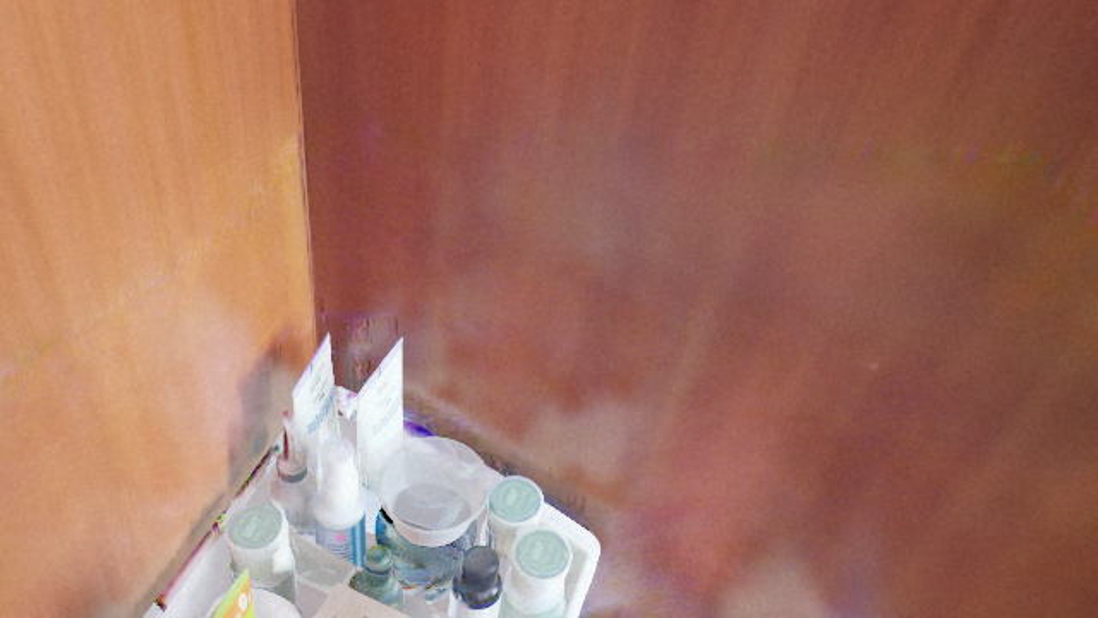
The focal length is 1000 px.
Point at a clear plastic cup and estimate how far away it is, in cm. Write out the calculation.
Pixel: (457, 481)
Endpoints: (394, 525), (469, 449)
Size in the image = √((469 − 394)² + (525 − 449)²) = 107 px
True size ≈ 6.1 cm
Distance from the camera = focal length × true size ÷ size in the image = 1000 × 6.1 ÷ 107 = 57.0 cm
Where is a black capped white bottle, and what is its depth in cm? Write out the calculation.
Pixel: (479, 599)
Endpoints: (453, 579), (502, 585)
Size in the image = √((502 − 453)² + (585 − 579)²) = 49 px
True size ≈ 2.6 cm
Distance from the camera = focal length × true size ÷ size in the image = 1000 × 2.6 ÷ 49 = 53.1 cm
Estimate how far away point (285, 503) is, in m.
0.534
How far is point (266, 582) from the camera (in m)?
0.530
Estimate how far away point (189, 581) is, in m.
0.513
